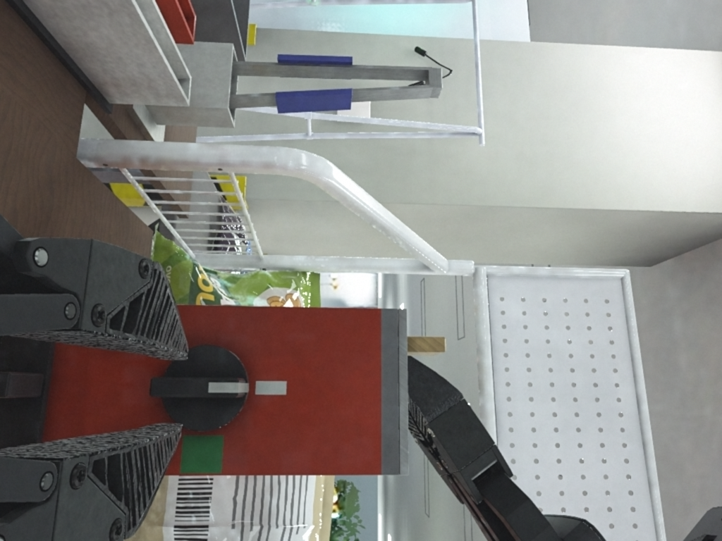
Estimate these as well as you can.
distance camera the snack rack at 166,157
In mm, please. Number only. 336
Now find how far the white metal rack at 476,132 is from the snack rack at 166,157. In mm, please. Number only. 1354
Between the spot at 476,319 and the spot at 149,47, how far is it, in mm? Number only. 437
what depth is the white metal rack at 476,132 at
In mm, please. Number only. 1557
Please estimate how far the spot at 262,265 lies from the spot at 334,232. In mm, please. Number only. 1487
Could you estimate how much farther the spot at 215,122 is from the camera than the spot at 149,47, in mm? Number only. 145
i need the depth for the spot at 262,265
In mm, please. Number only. 584
